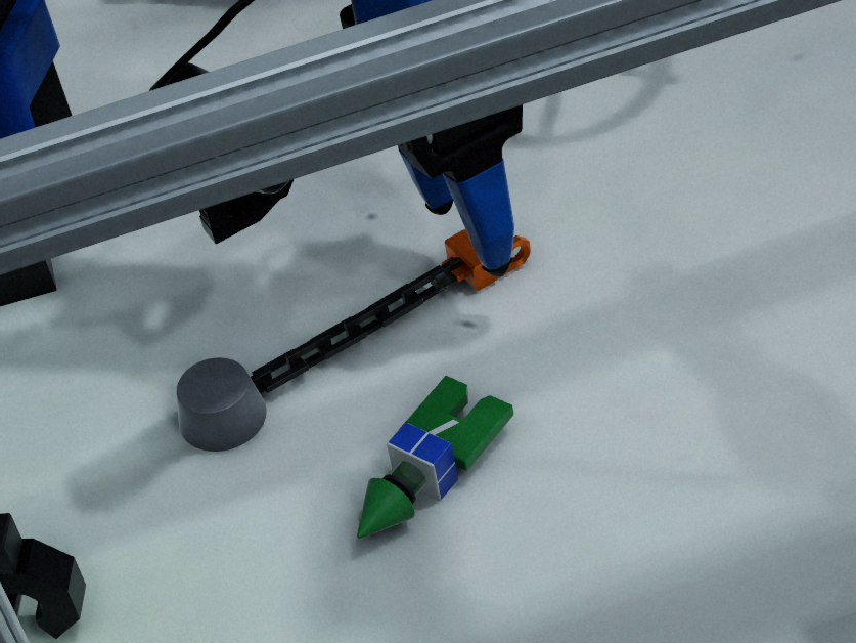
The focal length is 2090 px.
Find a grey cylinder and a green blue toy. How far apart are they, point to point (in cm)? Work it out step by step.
Grey cylinder: at (236, 409), depth: about 81.8 cm
Green blue toy: at (437, 454), depth: about 78.1 cm
Gap in the image plane: about 7.9 cm
Depth gap = 81.8 - 78.1 = 3.7 cm
Distance = sqrt(gap in the image plane^2 + depth gap^2) = sqrt(7.9^2 + 3.7^2) = 8.7 cm
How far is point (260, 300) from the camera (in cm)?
88.0
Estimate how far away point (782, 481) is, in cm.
77.5
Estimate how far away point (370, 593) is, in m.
0.771
